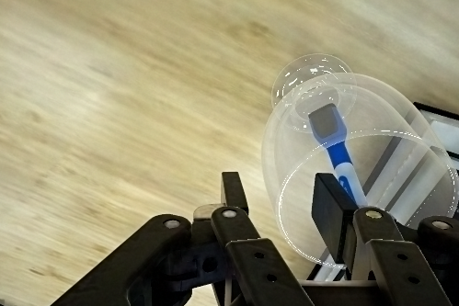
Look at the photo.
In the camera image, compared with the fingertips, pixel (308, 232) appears lower.
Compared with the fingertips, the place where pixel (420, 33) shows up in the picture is higher.
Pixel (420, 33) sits 0.18 meters from the gripper's fingertips.
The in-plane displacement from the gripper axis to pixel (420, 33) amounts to 0.11 meters to the right and 0.06 meters up.
